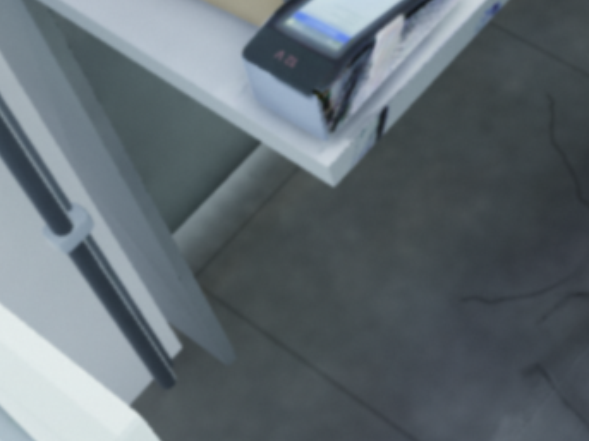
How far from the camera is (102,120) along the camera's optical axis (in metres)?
1.31

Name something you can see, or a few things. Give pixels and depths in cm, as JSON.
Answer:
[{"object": "card payment machine", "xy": [366, 35], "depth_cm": 88.3}]

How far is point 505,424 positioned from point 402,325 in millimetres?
210

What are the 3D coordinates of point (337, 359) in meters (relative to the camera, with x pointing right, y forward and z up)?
(0.060, 1.753, -0.194)

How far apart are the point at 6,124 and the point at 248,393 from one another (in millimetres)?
621

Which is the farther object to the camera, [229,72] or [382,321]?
[382,321]

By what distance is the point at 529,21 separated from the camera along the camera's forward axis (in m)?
2.00

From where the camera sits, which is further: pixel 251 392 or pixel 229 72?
pixel 251 392

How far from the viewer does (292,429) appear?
1710 millimetres

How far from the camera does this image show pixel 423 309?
5.798ft

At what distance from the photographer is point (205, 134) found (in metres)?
1.85

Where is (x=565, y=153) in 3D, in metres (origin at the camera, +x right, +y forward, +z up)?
(0.405, 1.859, 0.101)

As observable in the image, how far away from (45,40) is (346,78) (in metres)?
0.42

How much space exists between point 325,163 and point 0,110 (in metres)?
0.49

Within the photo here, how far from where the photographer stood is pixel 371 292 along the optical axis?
1798mm

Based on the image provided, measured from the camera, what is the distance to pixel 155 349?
1.70m

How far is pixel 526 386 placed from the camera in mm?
1675
